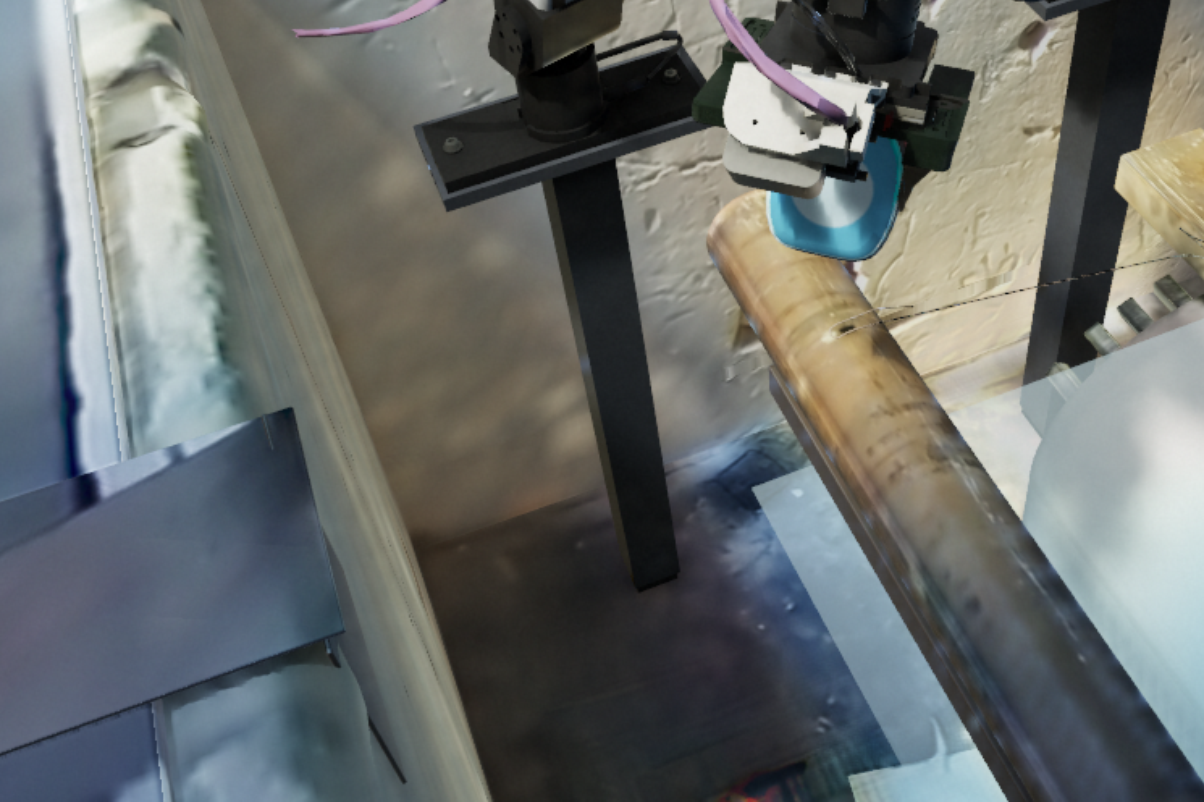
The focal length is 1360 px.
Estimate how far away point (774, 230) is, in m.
0.725
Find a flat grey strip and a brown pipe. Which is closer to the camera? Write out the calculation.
Flat grey strip: pixel (130, 621), depth ≈ 44.1 cm
Brown pipe: pixel (976, 608), depth ≈ 73.1 cm
Compare the depths: 44.1 < 73.1
Answer: flat grey strip
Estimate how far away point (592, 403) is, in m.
1.292
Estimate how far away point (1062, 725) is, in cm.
67.8
